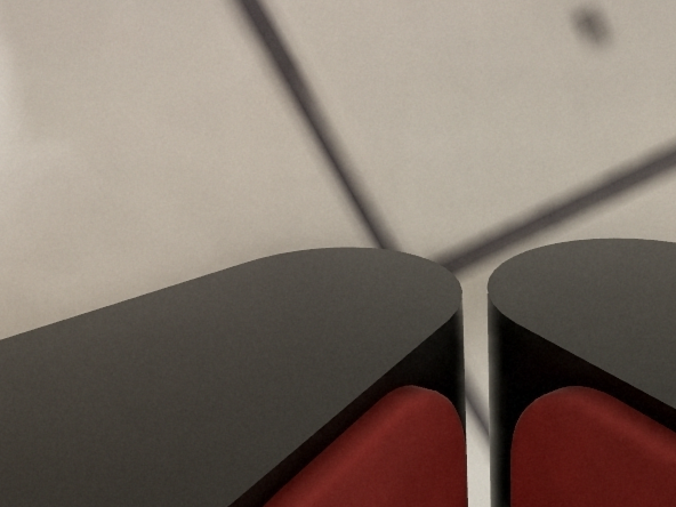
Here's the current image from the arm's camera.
In this picture, how far from the camera is the surface at (442,8)? Measure in cm. Number only. 12.2
The surface at (290,101) is how far from the camera? Measure in cm. Number only. 12.8
What is the true 3D distance from the surface at (65,38) to the surface at (180,348)? Measure in cm. Number only. 8.2
What's the depth to the surface at (180,348)? Measure in cm. Number only. 6.3
Say the depth of the surface at (65,38). Measure in cm. Number only. 12.7
How far away from the viewer does the surface at (17,290) sit? Measure in cm. Number only. 14.3
